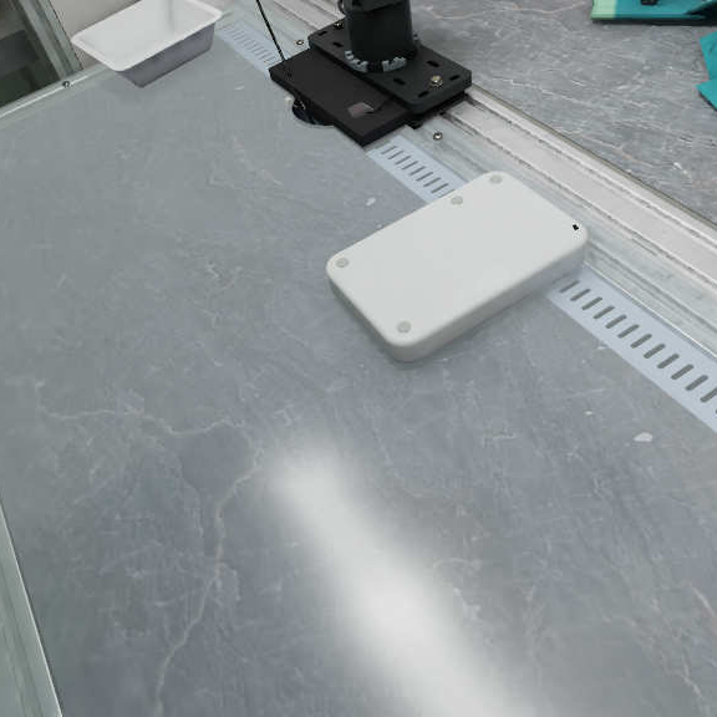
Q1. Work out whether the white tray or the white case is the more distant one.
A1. white tray

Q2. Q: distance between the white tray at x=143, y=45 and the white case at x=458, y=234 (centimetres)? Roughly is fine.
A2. 55

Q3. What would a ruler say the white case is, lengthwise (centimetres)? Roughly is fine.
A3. 17

